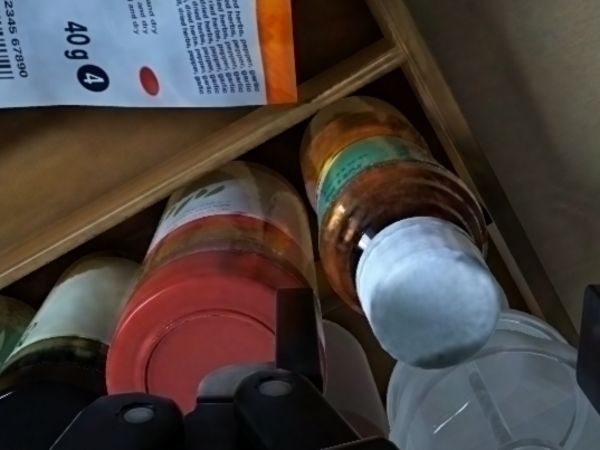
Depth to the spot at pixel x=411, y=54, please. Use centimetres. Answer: Approximately 26.5 cm.
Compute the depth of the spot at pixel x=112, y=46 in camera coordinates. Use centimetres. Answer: About 24.7 cm from the camera.
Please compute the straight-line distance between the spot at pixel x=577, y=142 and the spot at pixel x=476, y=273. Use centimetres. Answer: 17.4 cm
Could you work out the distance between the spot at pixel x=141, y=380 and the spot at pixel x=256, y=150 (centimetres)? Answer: Close to 12.6 cm.
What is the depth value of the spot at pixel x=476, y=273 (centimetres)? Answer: The camera is 17.6 cm from the spot at pixel x=476, y=273.
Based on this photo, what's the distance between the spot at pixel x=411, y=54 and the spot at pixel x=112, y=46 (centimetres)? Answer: 9.1 cm or so.
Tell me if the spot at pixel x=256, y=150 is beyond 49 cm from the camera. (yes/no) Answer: no
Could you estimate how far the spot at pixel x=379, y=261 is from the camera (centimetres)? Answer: About 18.3 cm from the camera.
